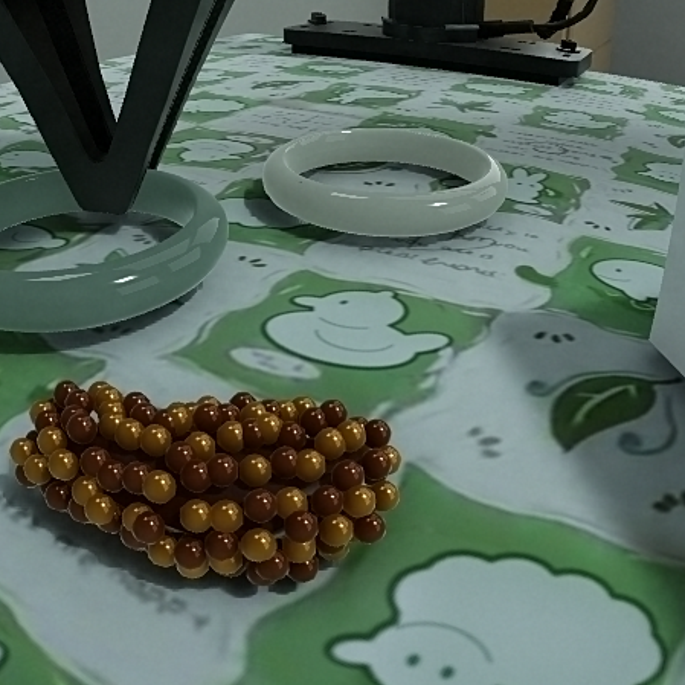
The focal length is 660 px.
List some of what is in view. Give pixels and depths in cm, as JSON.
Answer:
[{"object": "brown beaded jewelry", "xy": [135, 478], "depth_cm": 7.3}, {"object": "green jade bangle", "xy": [208, 243], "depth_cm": 12.9}, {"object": "pale jade bangle", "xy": [469, 162], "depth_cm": 19.0}]

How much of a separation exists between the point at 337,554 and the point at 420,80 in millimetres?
313

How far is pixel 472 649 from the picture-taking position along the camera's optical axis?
0.071 m

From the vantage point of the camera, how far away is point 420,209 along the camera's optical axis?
0.153 meters

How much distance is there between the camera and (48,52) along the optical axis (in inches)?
5.21

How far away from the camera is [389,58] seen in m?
0.379

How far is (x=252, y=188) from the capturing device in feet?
0.627

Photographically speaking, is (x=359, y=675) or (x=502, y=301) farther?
(x=502, y=301)

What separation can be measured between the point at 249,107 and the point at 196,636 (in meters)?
0.250

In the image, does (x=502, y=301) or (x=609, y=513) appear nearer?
(x=609, y=513)

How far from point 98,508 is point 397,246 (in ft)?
0.343

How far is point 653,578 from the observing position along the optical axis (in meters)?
0.077

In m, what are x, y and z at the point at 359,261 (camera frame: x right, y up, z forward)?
(0.004, 0.019, 0.152)

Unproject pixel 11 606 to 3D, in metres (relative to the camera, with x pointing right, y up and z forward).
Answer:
(-0.040, -0.034, 0.071)

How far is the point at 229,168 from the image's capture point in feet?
0.677

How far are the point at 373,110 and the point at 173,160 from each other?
104mm

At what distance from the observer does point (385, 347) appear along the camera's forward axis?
123 millimetres

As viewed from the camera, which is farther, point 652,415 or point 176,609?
point 652,415
